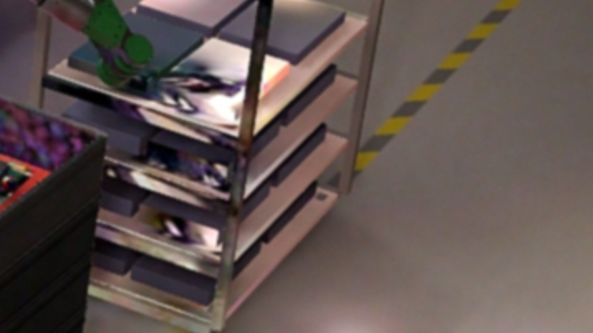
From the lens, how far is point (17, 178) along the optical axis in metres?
4.49

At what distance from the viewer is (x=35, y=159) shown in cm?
456.2

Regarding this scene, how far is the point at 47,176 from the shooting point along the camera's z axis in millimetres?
4309

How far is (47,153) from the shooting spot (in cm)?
454.4

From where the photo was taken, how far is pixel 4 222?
418.0 centimetres

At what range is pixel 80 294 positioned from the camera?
4604mm

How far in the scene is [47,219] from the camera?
4.34 metres

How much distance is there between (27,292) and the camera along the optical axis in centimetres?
437.1

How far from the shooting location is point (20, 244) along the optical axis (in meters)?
4.28
